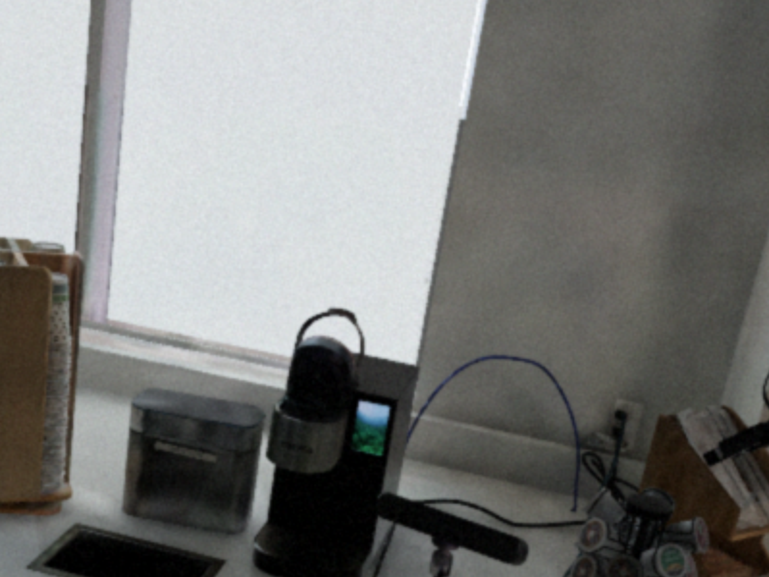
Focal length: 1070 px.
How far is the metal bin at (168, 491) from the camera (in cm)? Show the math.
Actual size ≈ 24.3 cm
Opposite edges: (127, 452), (257, 470)
Size in pixels = √((257 − 127)² + (470 − 452)²) = 131 px
Depth = focal length × actual size / size in pixels = 1070 × 24.3 / 131 = 198.5 cm
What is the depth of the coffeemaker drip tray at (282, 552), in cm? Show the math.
Actual size ≈ 19.8 cm
Opposite edges: (254, 545), (364, 573)
Size in pixels = √((364 − 254)² + (573 − 545)²) = 114 px
Depth = focal length × actual size / size in pixels = 1070 × 19.8 / 114 = 185.8 cm
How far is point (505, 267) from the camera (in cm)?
232.1
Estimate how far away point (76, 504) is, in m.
2.019
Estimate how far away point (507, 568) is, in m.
2.015
